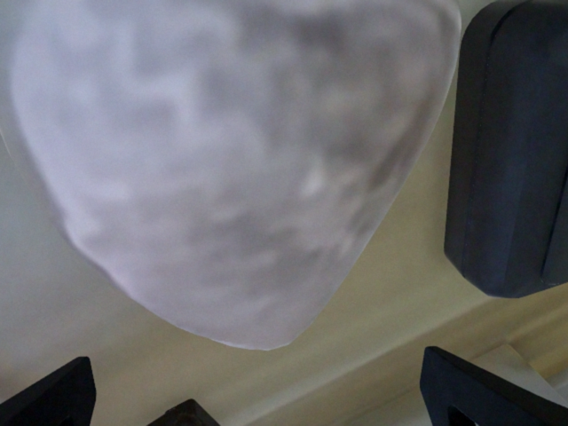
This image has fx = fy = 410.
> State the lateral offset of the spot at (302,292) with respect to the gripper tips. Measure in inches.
right by 0.5
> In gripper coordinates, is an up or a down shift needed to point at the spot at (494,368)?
down
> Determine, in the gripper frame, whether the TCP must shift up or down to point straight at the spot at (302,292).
up
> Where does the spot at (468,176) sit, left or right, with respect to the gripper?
right
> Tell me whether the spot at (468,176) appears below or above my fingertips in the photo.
above
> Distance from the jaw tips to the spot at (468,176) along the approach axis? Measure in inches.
2.4
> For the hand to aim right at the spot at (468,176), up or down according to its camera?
up
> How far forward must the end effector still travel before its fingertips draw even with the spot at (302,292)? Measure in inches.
0.3
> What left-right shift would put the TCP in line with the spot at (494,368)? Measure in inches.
right by 5.7
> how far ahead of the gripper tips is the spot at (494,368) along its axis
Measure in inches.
4.0
